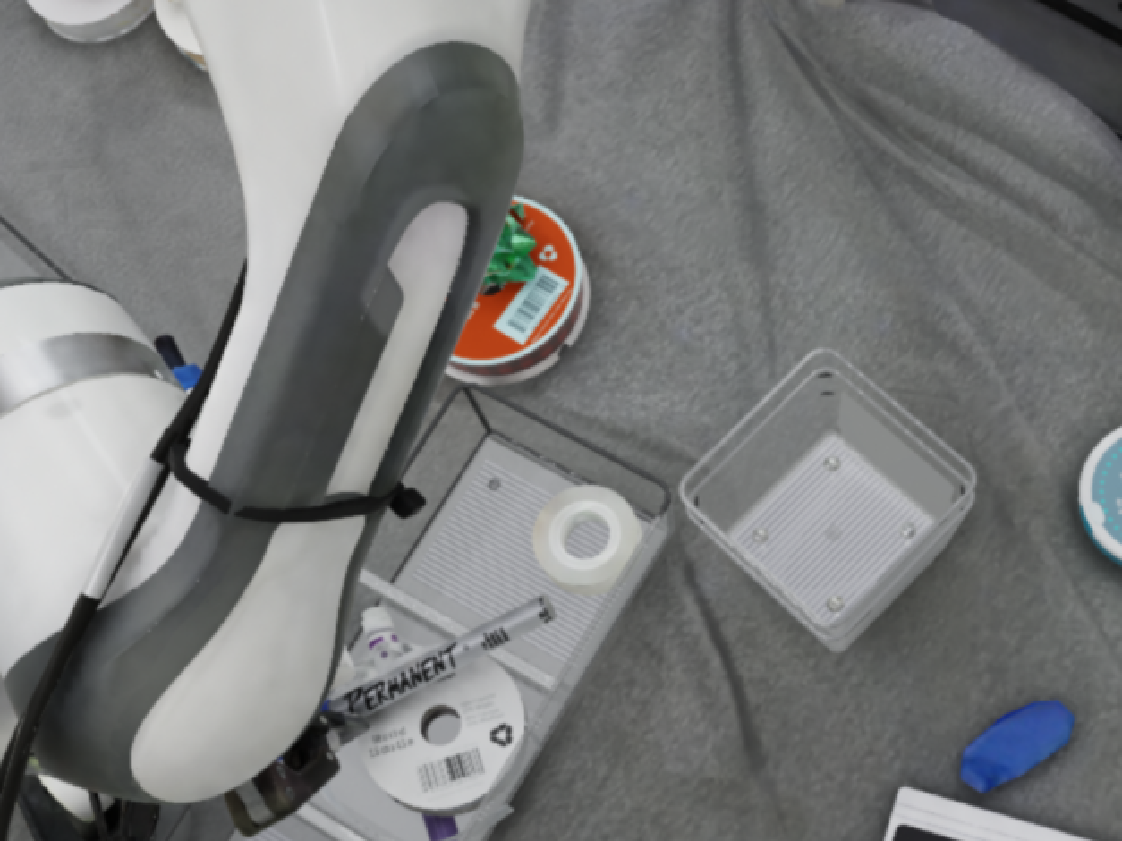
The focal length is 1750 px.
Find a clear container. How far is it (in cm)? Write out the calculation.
Pixel: (791, 487)
Endpoints: (750, 409), (908, 561)
Apparent size = sqrt((908 - 750)^2 + (561 - 409)^2) = 219 px
Physical size: about 10.3 cm
Distance from the camera = focal length * physical size / apparent size = 1750 * 10.3 / 219 = 82.3 cm
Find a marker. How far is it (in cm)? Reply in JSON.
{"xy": [476, 639], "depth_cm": 83.3}
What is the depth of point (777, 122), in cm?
96.6
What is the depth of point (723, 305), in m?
0.935
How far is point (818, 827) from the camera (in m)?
0.845
